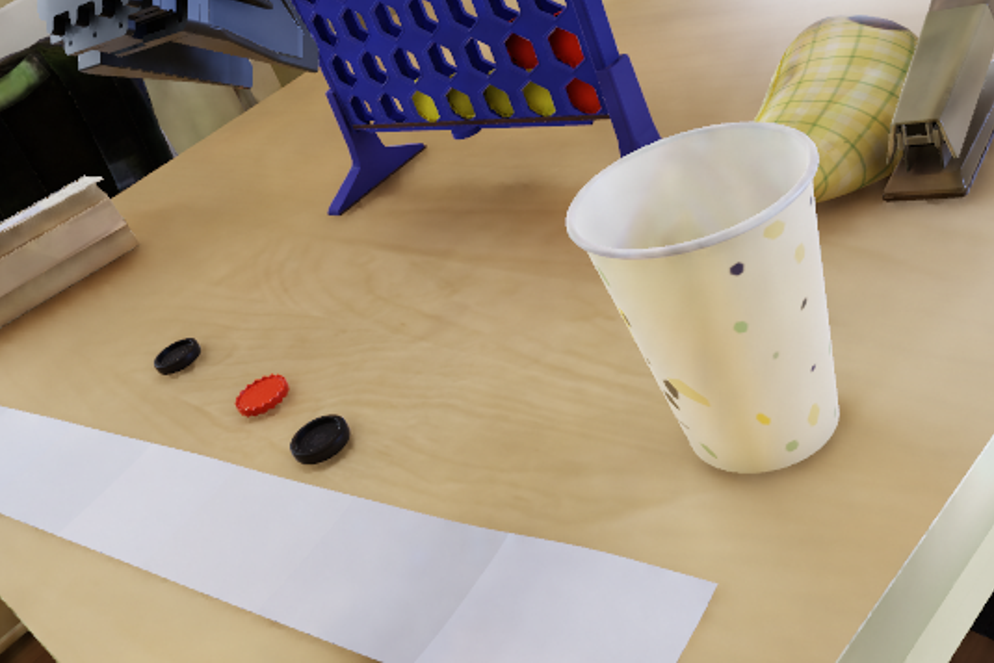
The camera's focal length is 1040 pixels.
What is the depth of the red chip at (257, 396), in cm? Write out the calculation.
Actual span ~ 3.1 cm
Edges: (237, 409), (286, 380)
Span in pixels = sqrt((286 - 237)**2 + (409 - 380)**2) = 57 px
Distance from the camera = focal length * actual span / span in pixels = 1040 * 3.1 / 57 = 56.6 cm
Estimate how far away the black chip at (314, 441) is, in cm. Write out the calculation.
Actual span ~ 3.2 cm
Edges: (292, 453), (348, 425)
Span in pixels = sqrt((348 - 292)**2 + (453 - 425)**2) = 63 px
Distance from the camera = focal length * actual span / span in pixels = 1040 * 3.2 / 63 = 52.8 cm
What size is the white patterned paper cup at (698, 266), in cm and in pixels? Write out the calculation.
Actual span ~ 12.9 cm
Edges: (688, 132), (714, 465)
Span in pixels = sqrt((714 - 688)**2 + (465 - 132)**2) = 334 px
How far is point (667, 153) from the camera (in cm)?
40.5
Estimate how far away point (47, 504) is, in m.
0.592
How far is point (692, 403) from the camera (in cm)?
38.6
